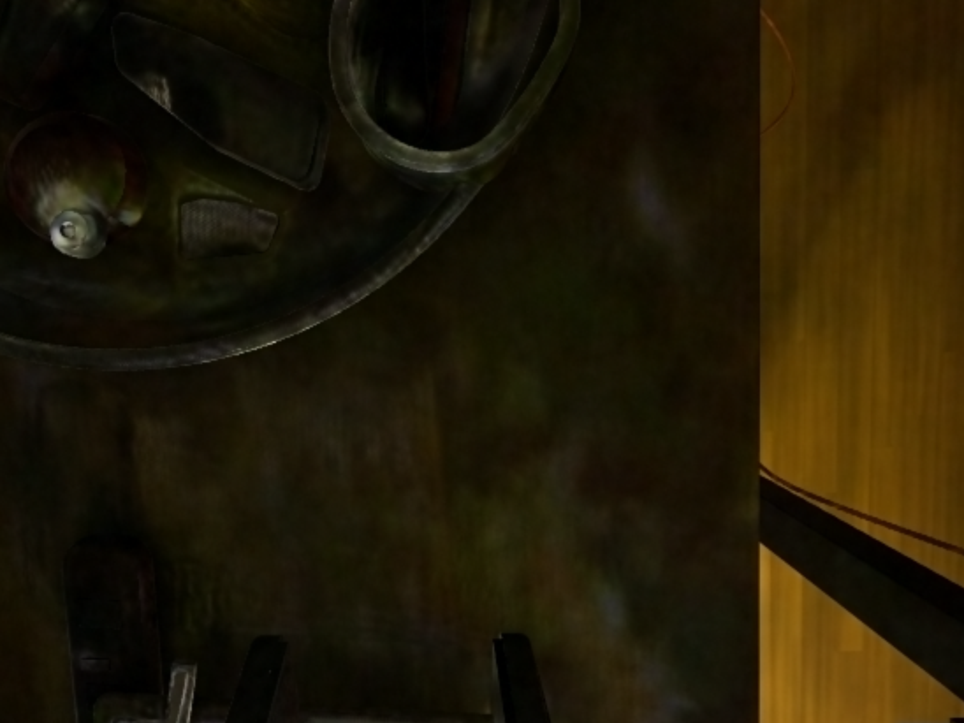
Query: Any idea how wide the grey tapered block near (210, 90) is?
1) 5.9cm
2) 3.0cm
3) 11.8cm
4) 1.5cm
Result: 2
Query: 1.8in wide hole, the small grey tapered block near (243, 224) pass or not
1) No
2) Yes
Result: 2
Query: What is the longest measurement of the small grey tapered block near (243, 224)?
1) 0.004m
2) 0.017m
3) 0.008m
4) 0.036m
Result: 4
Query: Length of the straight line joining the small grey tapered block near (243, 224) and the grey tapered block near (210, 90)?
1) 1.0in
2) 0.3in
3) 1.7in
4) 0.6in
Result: 3
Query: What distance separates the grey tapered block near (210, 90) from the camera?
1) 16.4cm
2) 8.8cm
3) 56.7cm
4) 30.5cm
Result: 1
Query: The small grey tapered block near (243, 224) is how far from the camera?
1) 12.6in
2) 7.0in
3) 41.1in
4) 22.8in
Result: 2
